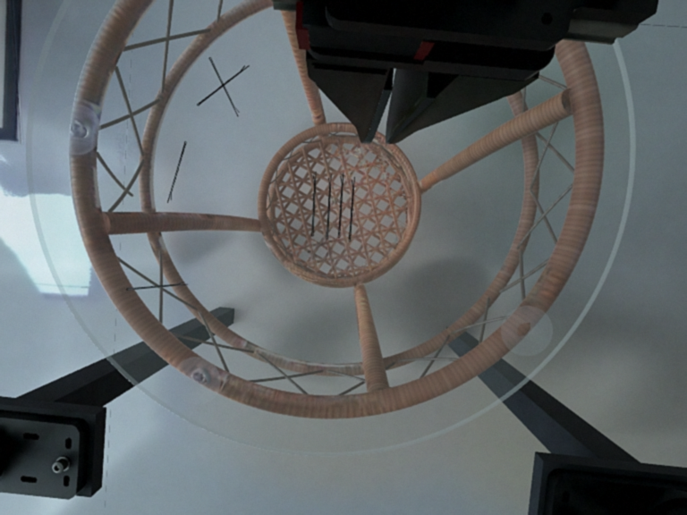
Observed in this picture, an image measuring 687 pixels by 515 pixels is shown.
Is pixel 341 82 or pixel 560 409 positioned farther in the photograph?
pixel 560 409

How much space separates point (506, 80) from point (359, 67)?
40 millimetres

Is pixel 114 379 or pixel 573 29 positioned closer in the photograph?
pixel 573 29

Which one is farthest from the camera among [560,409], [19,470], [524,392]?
[524,392]

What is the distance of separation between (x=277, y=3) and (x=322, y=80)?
2.3cm

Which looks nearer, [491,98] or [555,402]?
[491,98]

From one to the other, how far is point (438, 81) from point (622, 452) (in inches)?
17.11

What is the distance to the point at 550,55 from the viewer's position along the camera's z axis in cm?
7.1

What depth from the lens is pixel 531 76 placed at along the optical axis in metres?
0.076

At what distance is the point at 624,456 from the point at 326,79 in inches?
17.85

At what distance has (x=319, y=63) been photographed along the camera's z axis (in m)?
0.076

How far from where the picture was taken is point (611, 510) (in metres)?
0.249

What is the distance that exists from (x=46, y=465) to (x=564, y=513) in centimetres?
45.6

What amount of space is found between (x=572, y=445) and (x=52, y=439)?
530 mm

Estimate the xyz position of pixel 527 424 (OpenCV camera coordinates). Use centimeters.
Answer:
(26.2, 23.7, 41.7)

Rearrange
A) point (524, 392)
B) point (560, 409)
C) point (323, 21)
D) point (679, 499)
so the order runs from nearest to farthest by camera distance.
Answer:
point (323, 21) → point (679, 499) → point (560, 409) → point (524, 392)

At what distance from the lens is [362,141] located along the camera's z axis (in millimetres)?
150

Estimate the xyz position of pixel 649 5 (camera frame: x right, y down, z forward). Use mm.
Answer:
(63, -52, 60)

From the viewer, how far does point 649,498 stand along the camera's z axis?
9.67 inches

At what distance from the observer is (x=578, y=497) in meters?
0.250

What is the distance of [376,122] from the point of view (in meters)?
0.119

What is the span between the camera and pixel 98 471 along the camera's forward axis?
0.281m

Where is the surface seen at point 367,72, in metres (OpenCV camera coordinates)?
(0.006, -0.049, 0.077)
